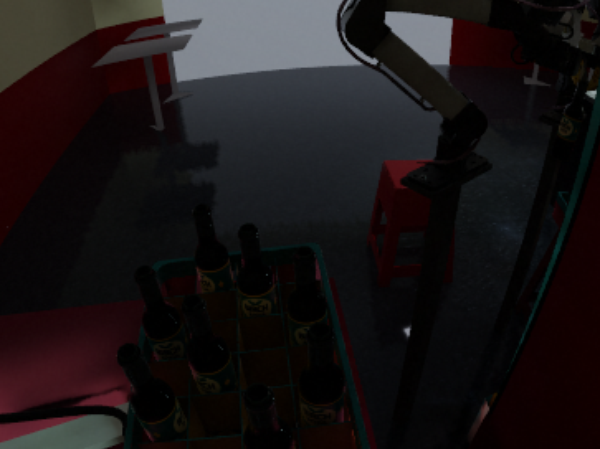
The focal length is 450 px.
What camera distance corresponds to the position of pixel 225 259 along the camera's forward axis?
2.151 ft

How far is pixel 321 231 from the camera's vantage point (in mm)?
2316

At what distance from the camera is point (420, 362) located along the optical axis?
46.44 inches

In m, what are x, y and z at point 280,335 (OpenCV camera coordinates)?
(-0.029, 0.162, 0.642)

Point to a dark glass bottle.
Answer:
(222, 373)

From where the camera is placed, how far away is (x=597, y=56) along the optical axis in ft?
2.797

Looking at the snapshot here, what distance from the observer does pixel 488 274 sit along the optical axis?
1.981 m

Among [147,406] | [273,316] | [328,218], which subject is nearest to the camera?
[147,406]

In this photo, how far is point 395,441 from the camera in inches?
52.15

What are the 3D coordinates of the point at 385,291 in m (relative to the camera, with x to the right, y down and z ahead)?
(0.376, 0.289, 1.926)

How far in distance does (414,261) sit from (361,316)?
1.468 ft

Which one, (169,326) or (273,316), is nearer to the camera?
(169,326)

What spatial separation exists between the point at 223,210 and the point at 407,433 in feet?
5.328

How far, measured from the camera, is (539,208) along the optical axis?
1.340 m

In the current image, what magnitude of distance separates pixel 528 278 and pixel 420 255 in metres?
0.541

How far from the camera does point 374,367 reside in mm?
1589

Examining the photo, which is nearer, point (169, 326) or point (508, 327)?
point (169, 326)

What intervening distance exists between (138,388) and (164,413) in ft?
0.145
